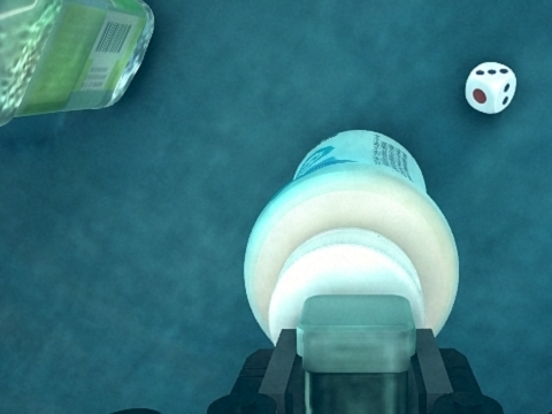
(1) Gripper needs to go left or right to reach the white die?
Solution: Right
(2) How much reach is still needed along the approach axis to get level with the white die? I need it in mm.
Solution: ~153 mm
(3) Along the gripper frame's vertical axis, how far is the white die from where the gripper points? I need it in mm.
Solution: Up 72 mm
